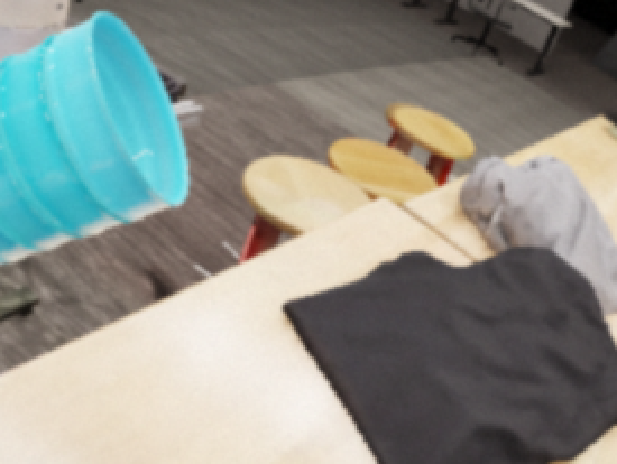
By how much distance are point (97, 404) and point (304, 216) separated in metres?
0.948

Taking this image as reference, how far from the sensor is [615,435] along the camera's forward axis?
63.5cm

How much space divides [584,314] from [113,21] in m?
0.655

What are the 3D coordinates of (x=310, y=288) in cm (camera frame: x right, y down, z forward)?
(0.3, 5.8, 64.2)

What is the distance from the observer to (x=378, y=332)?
1.893 ft

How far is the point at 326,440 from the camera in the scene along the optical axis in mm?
486

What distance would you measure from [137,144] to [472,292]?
1.627 ft

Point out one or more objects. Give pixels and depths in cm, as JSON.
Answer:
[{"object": "black cloth", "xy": [492, 330], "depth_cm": 61.5}]

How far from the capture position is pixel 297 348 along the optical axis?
1.840 ft

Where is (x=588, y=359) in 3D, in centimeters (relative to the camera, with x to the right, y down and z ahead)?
(32.9, 13.5, 65.6)

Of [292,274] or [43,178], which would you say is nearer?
[43,178]

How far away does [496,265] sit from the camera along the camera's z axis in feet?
2.313

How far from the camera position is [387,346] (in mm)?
565

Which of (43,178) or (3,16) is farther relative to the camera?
(3,16)

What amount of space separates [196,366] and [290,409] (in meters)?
0.087

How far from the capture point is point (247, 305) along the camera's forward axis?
1.915 feet

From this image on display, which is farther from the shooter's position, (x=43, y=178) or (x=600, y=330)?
(x=600, y=330)

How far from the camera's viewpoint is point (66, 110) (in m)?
0.171
